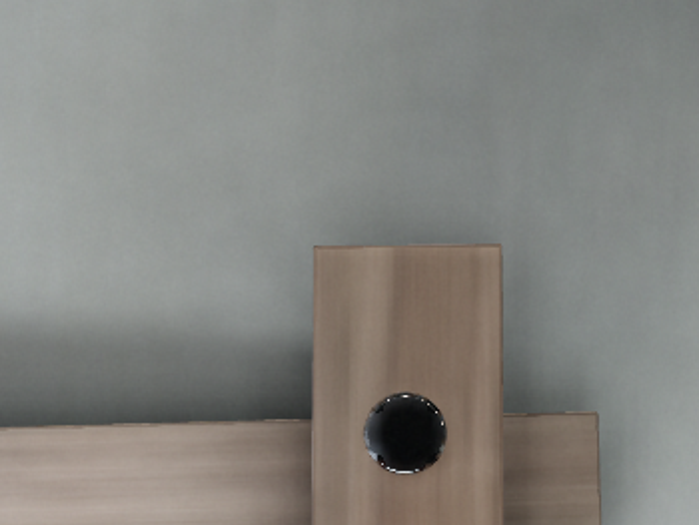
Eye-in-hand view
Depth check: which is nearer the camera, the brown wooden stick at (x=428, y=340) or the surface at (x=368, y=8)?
The brown wooden stick at (x=428, y=340)
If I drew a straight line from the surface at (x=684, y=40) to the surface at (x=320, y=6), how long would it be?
Approximately 4.5 centimeters
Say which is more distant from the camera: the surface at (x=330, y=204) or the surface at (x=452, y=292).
The surface at (x=330, y=204)
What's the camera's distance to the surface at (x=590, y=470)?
Approximately 14.5 centimeters
